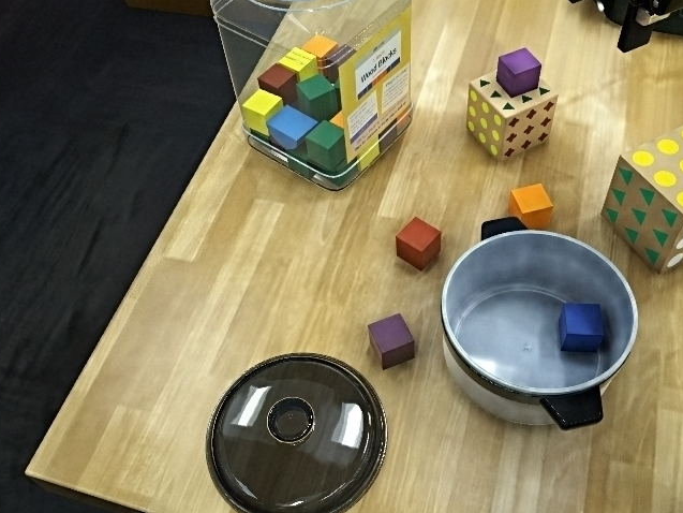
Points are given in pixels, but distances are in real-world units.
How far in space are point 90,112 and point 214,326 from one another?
1473 mm

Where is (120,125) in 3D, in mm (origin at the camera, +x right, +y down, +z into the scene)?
(-563, -335, 1797)

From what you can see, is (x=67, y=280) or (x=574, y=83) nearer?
(x=574, y=83)

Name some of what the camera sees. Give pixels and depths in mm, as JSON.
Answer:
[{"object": "large wooden cube", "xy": [643, 202], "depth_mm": 515}, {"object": "grey container", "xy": [492, 337], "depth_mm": 512}, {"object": "wooden puzzle cube", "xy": [517, 126], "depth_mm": 587}, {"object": "purple cube", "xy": [524, 68], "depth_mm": 567}, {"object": "orange cube", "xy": [535, 208], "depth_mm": 550}, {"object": "dark brown lid", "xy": [318, 421], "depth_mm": 467}]

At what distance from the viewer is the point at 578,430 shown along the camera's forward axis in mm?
469

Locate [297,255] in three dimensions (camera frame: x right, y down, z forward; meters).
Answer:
(-0.036, 0.000, 0.576)

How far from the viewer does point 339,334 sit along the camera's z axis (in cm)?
52.9

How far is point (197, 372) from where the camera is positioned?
0.520 metres

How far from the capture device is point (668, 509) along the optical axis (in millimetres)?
435

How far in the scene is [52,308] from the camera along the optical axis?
1.477 metres

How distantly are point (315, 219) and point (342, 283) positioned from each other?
7.1 centimetres

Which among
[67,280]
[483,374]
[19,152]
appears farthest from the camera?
[19,152]

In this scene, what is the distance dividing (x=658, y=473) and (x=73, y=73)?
187.4 cm

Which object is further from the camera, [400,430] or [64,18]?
[64,18]

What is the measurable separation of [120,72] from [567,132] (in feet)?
5.158

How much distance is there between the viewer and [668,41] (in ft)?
2.267

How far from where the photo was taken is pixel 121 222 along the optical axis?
1.601m

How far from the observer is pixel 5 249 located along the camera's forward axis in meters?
1.584
